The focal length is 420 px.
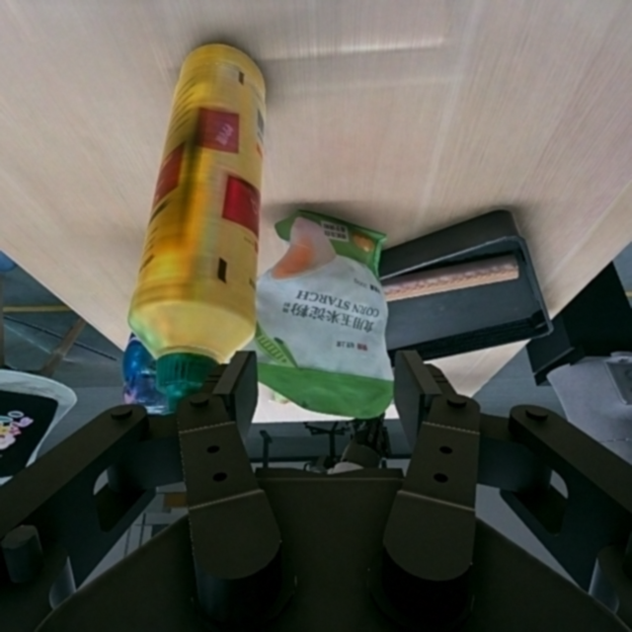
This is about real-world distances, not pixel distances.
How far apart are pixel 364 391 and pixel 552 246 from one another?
0.28 metres

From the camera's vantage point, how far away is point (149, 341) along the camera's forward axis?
0.629 feet

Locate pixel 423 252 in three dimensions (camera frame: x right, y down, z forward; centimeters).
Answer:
(11.2, -6.7, 44.0)

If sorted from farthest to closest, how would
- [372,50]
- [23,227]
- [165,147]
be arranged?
[23,227], [372,50], [165,147]

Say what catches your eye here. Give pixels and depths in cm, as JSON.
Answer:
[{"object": "wooden rolling pin", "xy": [423, 283], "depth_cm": 48.8}, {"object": "yellow bottle", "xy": [195, 217], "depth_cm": 20.2}]

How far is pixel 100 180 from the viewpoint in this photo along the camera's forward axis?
371 mm

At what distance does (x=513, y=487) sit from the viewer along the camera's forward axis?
0.11 m

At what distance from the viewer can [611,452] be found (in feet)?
0.30

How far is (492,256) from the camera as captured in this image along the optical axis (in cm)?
47.8

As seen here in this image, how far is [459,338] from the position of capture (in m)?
0.66

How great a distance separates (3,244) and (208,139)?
14.02 inches

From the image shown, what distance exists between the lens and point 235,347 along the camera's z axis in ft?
0.67

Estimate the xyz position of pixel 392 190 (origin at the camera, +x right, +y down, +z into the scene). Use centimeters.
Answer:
(7.1, -11.6, 38.9)

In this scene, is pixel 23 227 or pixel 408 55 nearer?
pixel 408 55

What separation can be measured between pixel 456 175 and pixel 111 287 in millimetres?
427

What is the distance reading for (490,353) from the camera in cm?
76.5

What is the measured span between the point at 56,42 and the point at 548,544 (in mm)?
355

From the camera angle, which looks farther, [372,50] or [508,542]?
[372,50]
